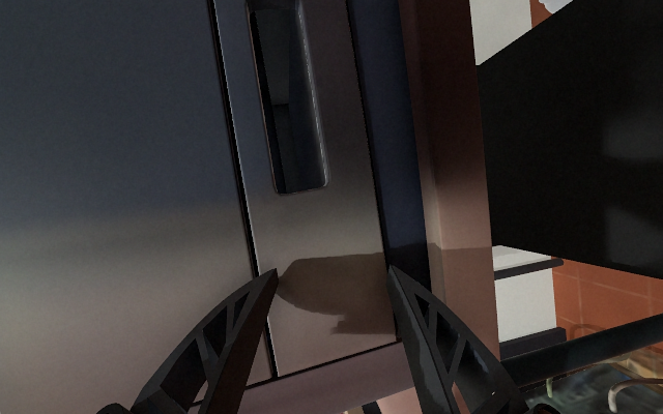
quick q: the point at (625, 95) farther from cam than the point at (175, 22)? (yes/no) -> yes
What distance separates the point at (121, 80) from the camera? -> 109 millimeters
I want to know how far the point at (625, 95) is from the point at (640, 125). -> 54 millimeters
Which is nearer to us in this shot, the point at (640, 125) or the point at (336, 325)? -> the point at (336, 325)
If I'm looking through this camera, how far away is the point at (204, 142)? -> 116 millimeters
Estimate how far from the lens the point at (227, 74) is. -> 118 millimeters
